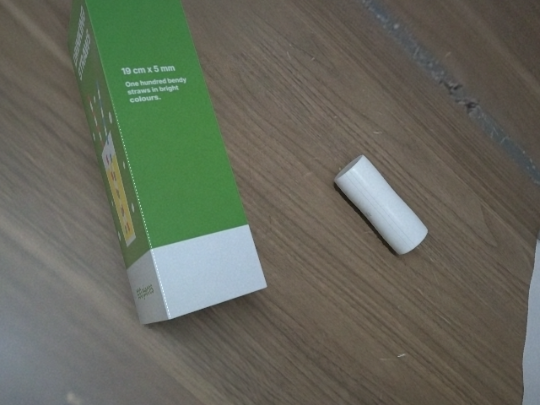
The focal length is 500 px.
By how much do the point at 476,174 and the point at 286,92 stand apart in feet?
0.654

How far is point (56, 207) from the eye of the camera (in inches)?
12.29

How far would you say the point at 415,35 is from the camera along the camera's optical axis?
1.588ft

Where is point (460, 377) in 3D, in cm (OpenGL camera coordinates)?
(15.2, -14.0, -40.2)

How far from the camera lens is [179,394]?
1.027 feet

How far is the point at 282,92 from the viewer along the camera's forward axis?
0.404 m

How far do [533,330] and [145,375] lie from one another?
0.339m

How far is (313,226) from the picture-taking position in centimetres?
38.3

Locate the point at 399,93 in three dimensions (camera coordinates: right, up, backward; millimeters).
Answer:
(117, 99, -456)

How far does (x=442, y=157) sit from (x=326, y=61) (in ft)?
0.450

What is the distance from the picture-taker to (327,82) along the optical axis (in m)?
0.425

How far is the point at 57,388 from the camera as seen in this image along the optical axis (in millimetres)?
287

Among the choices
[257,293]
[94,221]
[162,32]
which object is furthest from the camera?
[257,293]

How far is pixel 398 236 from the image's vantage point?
38.5 centimetres

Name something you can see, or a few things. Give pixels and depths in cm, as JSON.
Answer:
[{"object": "white roll", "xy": [393, 229], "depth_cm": 38.4}]

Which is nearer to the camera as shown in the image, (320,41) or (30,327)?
(30,327)

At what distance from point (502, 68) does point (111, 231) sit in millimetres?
428

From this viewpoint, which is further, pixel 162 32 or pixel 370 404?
pixel 370 404
